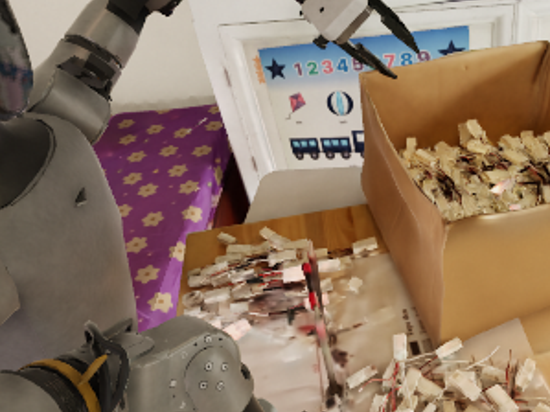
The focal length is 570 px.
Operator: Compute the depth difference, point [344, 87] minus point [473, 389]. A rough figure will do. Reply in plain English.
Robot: My estimate is 0.8 meters.
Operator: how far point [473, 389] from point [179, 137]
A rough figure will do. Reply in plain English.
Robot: My estimate is 1.3 meters.
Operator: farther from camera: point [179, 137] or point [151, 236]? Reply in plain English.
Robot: Point [179, 137] is the more distant one.
